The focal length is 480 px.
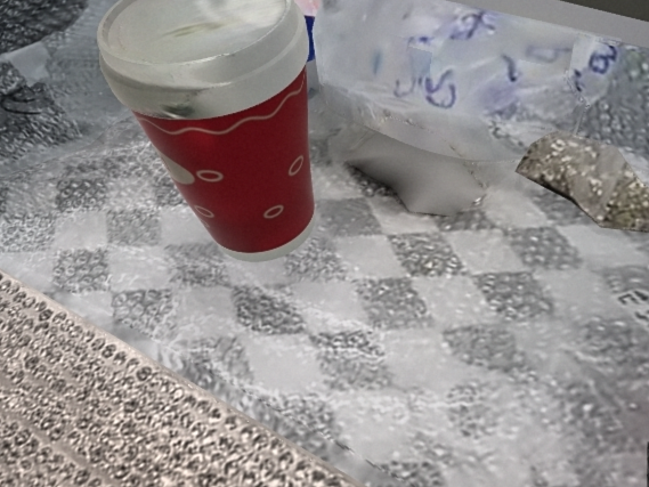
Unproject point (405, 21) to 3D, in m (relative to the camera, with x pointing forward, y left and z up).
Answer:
(0.284, -0.050, 0.137)

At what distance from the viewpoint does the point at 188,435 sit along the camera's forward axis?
20.1cm

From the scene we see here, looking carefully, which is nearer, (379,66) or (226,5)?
(226,5)

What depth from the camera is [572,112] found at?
0.282 metres

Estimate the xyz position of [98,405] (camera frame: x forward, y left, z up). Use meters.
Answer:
(0.214, 0.093, -0.066)

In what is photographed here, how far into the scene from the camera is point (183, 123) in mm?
190

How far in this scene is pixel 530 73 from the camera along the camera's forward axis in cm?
27.6

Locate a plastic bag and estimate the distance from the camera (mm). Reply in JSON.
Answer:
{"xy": [374, 37], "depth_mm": 297}

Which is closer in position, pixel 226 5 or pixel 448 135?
pixel 226 5

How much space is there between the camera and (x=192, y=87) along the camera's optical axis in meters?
0.176

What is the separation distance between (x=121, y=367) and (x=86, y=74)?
0.752 ft

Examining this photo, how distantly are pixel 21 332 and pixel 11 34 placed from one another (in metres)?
0.220

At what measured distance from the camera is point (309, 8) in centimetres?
34.5

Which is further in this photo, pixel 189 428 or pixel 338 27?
pixel 338 27

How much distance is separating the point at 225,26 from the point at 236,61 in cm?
2.6

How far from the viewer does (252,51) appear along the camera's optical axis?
0.174 metres

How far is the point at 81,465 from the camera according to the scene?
0.199 m

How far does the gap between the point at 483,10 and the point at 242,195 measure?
7.27 inches
